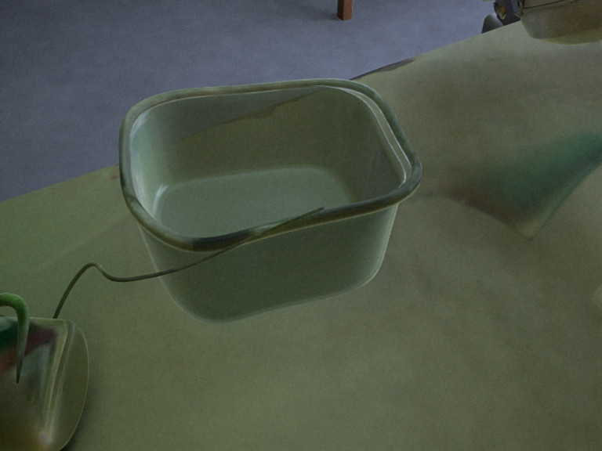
Looking through the camera, the spot at (x=399, y=27) is about 203.0 cm away.
Going straight from the spot at (x=406, y=42) to the clear tub at pixel (x=265, y=171) covers 163.7 cm.
Between the clear tub at pixel (x=265, y=171) and the spot at (x=286, y=71), the lens is nearest to the clear tub at pixel (x=265, y=171).
In camera coordinates, the spot at (x=50, y=407) has a depth of 28.7 cm.
The image puts the spot at (x=179, y=236) at a depth of 31.0 cm.
Along the camera's viewing axis, the spot at (x=273, y=79) is 183.9 cm out.
Measured from the camera, the spot at (x=36, y=423) is 27.6 cm away.
